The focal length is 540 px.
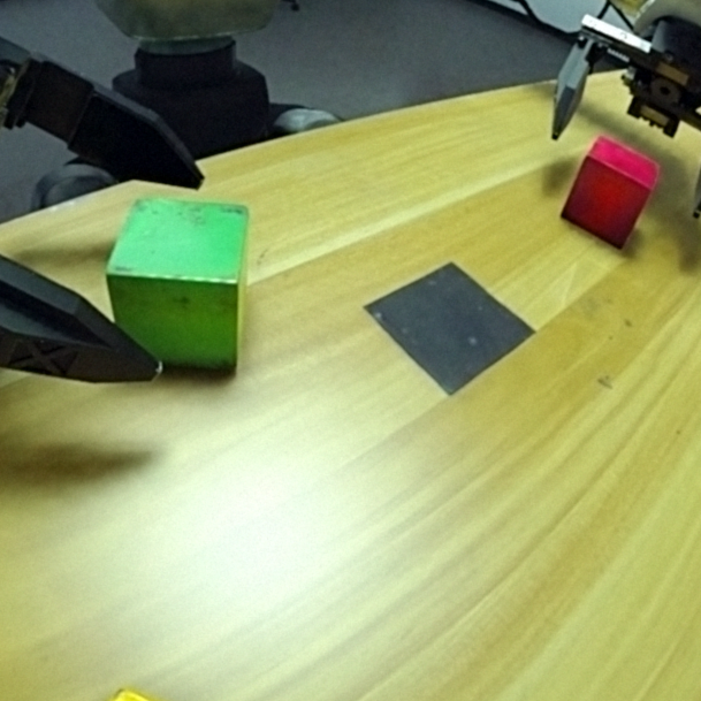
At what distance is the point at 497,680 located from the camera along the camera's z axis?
0.124 metres

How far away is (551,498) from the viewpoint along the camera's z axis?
0.163m

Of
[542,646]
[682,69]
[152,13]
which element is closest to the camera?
[542,646]

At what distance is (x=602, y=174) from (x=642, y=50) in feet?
0.312

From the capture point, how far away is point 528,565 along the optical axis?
0.483 feet

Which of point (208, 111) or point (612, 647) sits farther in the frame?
point (208, 111)

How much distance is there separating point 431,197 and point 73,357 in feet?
0.646

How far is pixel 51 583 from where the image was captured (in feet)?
0.391

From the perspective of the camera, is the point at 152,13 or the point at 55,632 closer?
the point at 55,632

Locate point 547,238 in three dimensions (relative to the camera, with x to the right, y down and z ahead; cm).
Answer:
(10.0, -5.3, 25.7)

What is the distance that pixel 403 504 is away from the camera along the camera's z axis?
155 mm

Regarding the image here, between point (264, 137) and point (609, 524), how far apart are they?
0.441m

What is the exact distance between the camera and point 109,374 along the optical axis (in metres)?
0.128

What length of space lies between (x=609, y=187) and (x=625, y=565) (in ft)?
0.592

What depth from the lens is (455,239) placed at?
0.796 feet

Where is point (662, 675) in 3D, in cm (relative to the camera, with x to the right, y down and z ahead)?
(9.7, 9.9, 12.6)

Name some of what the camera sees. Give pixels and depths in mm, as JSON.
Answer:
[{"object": "red block", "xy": [618, 169], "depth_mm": 237}, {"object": "green block", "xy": [170, 286], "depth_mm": 146}]

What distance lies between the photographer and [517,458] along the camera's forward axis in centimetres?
17.1
